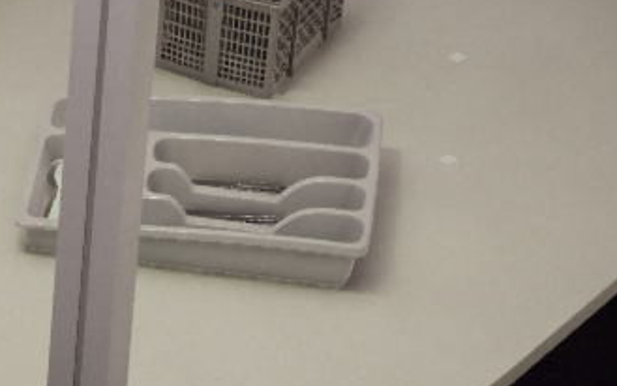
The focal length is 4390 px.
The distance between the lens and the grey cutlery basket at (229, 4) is four hundred seventy-six centimetres.
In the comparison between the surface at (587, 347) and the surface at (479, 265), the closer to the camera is the surface at (479, 265).
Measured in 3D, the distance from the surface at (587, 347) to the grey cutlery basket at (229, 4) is one hundred twenty-three centimetres.
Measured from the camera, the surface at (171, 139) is four hundred sixty-two centimetres away.
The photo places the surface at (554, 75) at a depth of four hundred ninety-two centimetres.
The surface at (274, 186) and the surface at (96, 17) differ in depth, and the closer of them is the surface at (96, 17).
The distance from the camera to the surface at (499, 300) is four hundred forty-nine centimetres.
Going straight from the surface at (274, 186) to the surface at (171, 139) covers twelve centimetres.
